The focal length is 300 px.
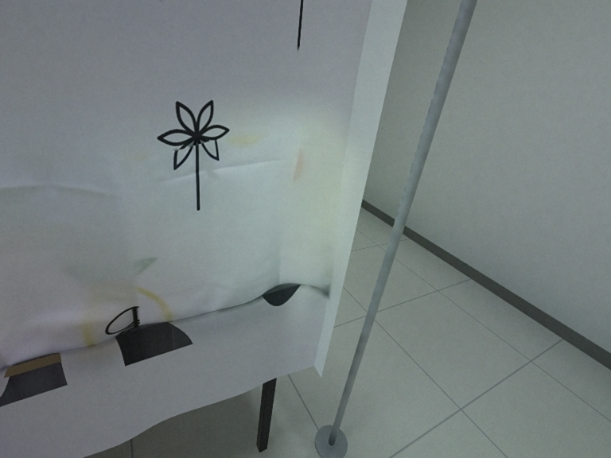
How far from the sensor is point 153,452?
3.304ft

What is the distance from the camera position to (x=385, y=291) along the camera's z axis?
1946 millimetres

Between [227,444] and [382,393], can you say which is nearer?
[227,444]

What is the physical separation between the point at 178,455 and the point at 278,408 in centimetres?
36.6

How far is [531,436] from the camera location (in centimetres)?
122.8

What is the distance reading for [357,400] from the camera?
1.265 meters

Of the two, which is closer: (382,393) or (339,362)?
(382,393)

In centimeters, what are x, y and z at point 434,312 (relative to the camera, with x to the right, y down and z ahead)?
(77.7, 50.4, 182.4)

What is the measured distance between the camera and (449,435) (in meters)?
1.187

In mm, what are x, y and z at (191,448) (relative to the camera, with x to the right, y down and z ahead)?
(-388, 745, 1032)

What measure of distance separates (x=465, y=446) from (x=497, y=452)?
0.123m

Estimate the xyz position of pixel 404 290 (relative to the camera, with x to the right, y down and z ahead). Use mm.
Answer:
(646, 402, 1980)

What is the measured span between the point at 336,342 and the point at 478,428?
0.665m

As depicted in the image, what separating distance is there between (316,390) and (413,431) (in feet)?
1.320

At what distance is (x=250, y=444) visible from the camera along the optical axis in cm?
106.7

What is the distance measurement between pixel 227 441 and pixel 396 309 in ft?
3.710

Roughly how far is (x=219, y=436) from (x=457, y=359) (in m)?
1.167

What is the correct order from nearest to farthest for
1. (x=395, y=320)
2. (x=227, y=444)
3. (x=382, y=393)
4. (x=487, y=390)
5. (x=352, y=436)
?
(x=227, y=444) → (x=352, y=436) → (x=382, y=393) → (x=487, y=390) → (x=395, y=320)

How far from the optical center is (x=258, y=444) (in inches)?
41.11

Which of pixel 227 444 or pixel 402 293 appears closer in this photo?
pixel 227 444

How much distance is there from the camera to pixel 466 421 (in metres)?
1.246

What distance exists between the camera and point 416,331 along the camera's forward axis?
5.453 feet

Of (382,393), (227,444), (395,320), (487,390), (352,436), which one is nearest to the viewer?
(227,444)
